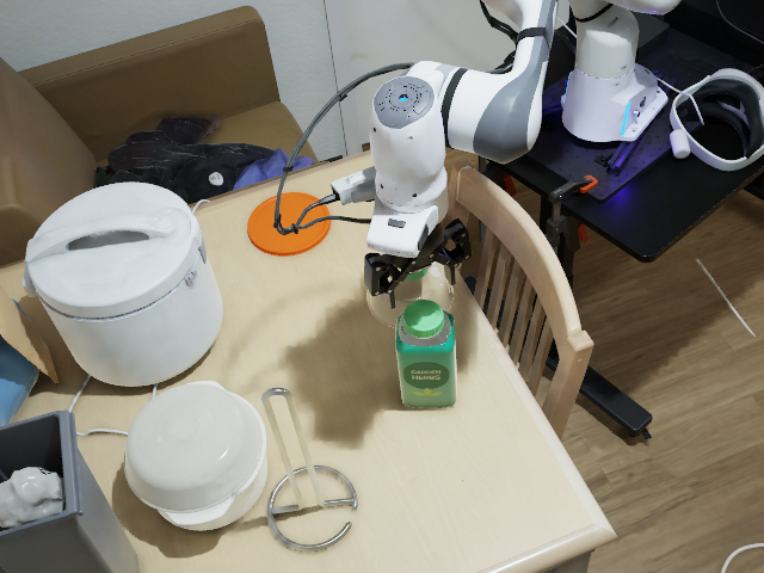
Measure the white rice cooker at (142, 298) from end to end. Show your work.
Actual size ≈ 33.0 cm
Edges: (70, 199), (192, 365)
Size in the image = √((192 − 70)² + (365 − 199)²) = 206 px
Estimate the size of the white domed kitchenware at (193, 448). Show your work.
Actual size ≈ 19.0 cm
Edges: (125, 448), (261, 448)
Size in the image = 261 − 125 = 136 px
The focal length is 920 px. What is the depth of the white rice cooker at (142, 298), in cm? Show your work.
Distance = focal length × actual size / size in the image = 920 × 33.0 / 206 = 147.4 cm
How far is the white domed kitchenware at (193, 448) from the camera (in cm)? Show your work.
Distance = focal length × actual size / size in the image = 920 × 19.0 / 136 = 128.5 cm
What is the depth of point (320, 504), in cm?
134.8
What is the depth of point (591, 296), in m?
2.553
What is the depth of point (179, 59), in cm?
233.4
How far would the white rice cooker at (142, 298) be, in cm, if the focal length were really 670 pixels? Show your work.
Distance = focal length × actual size / size in the image = 670 × 33.0 / 206 = 107.3 cm
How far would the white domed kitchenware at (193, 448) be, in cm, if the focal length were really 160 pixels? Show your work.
Distance = focal length × actual size / size in the image = 160 × 19.0 / 136 = 22.4 cm
